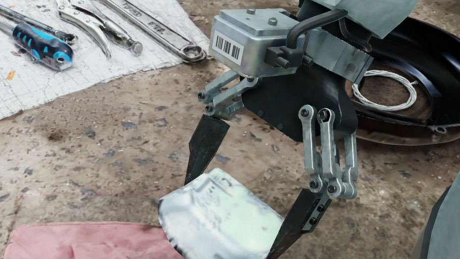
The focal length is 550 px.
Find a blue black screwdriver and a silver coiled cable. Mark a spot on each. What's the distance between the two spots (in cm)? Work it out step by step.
Blue black screwdriver: pixel (48, 51), depth ~ 68.6 cm
Silver coiled cable: pixel (383, 108), depth ~ 66.9 cm
Difference across the image ~ 42.1 cm
Depth difference = 68.6 - 66.9 = 1.7 cm
Total distance = sqrt(difference across the image**2 + depth difference**2) = sqrt(42.1**2 + 1.7**2) = 42.1 cm
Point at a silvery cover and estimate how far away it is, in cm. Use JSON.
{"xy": [235, 216], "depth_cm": 39.1}
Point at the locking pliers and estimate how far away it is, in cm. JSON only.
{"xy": [95, 22], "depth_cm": 75.1}
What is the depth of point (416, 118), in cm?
64.7
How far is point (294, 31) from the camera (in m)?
0.29
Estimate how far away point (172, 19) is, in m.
0.80
